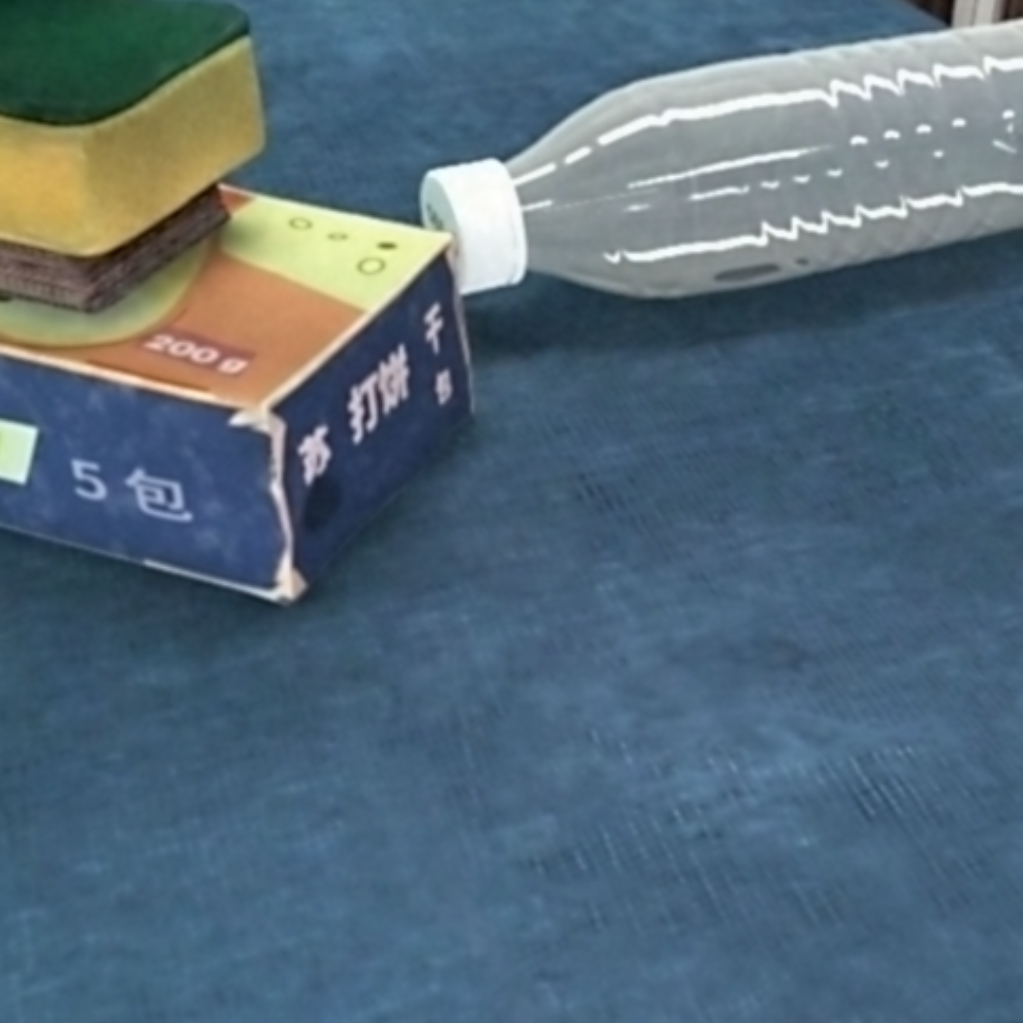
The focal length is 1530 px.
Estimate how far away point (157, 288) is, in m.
0.35
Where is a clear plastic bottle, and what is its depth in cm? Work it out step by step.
Pixel: (831, 163)
Endpoints: (802, 51), (845, 265)
Apparent size = √((845 − 802)² + (265 − 51)²) = 218 px
Physical size ≈ 6.2 cm
Depth = focal length × physical size ÷ apparent size = 1530 × 6.2 ÷ 218 = 43.5 cm
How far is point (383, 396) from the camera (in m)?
0.36
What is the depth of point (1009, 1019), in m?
0.27
